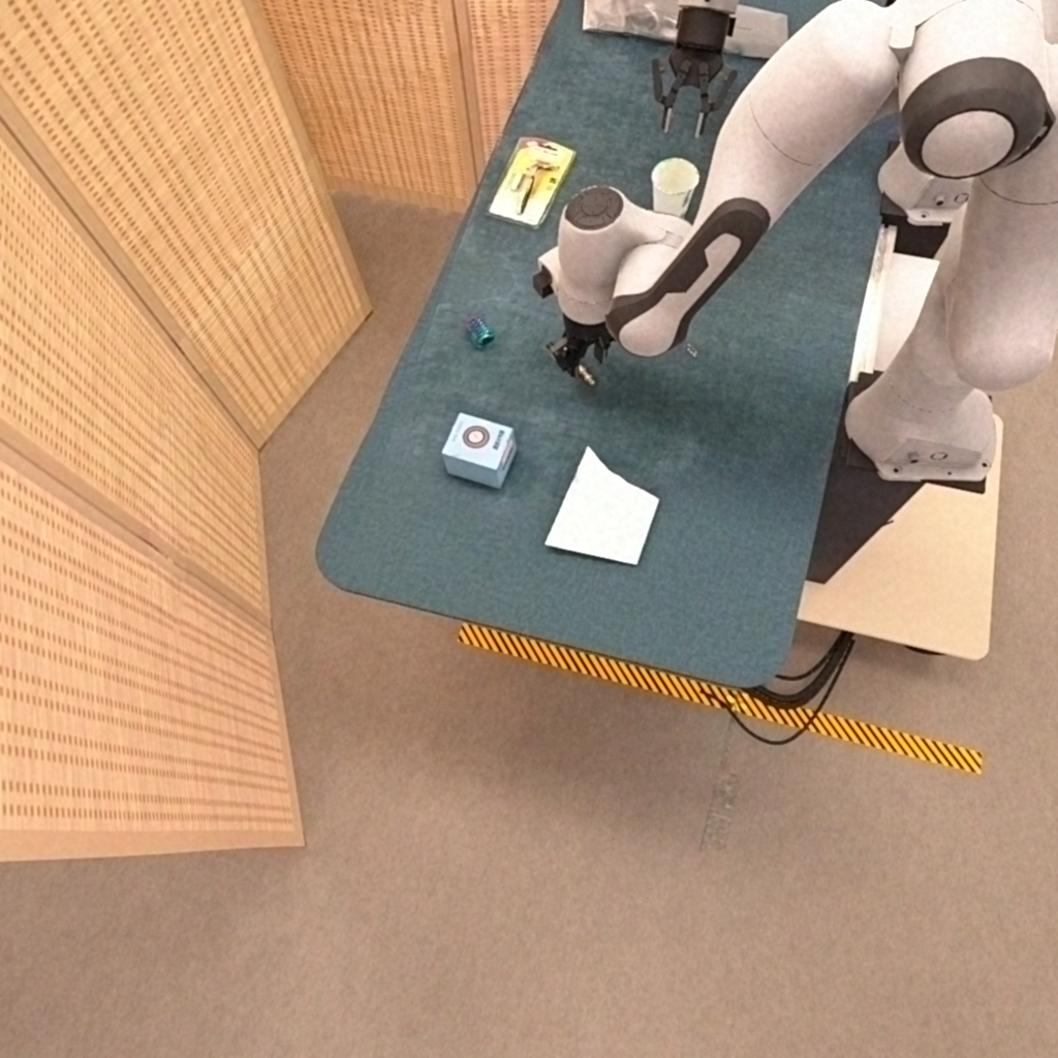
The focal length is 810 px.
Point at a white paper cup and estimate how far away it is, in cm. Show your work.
Location: (675, 177)
Edge pixels: (652, 180), (693, 191)
Apparent size = sqrt((693 - 652)^2 + (191 - 180)^2) = 42 px
Real size: about 7.1 cm
Depth = focal length * real size / apparent size = 810 * 7.1 / 42 = 136.9 cm
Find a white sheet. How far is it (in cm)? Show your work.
Location: (598, 511)
Edge pixels: (566, 495), (647, 531)
Apparent size = sqrt((647 - 566)^2 + (531 - 495)^2) = 89 px
Real size: about 13.3 cm
Depth = focal length * real size / apparent size = 810 * 13.3 / 89 = 121.0 cm
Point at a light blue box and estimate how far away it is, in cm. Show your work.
Location: (477, 461)
Edge pixels: (447, 440), (512, 460)
Apparent size = sqrt((512 - 447)^2 + (460 - 440)^2) = 68 px
Real size: about 10.9 cm
Depth = focal length * real size / apparent size = 810 * 10.9 / 68 = 129.8 cm
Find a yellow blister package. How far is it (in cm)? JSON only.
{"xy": [521, 200], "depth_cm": 144.7}
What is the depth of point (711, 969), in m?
1.65
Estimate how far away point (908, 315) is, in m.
1.38
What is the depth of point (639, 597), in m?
1.18
